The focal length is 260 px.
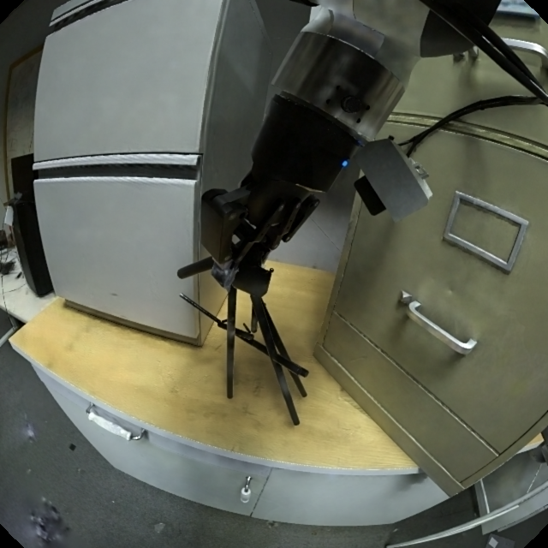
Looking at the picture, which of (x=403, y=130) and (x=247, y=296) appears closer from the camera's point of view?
(x=403, y=130)

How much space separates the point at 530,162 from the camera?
13.6 cm

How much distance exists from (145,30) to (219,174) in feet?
0.90

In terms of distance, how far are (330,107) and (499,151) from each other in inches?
7.65

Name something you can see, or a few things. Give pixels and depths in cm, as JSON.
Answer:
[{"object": "grey counter door", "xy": [159, 475], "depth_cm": 55.7}, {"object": "small black tripod", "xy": [251, 272], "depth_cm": 24.7}]

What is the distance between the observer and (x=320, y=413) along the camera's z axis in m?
0.37

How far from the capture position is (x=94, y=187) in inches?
12.60

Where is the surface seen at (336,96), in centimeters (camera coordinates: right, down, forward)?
(3.6, -10.4, 12.1)

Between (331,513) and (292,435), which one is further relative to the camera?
(331,513)

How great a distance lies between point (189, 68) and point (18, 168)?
881 millimetres

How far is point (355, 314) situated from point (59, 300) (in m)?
0.70

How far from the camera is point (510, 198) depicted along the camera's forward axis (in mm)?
164

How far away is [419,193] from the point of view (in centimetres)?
9.9

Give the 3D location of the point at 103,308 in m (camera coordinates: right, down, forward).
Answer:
(-0.345, 0.070, 0.433)

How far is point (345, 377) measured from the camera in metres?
0.41

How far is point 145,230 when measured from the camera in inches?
13.58

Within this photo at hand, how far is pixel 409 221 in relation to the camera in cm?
27.7

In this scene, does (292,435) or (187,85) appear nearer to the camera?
(187,85)
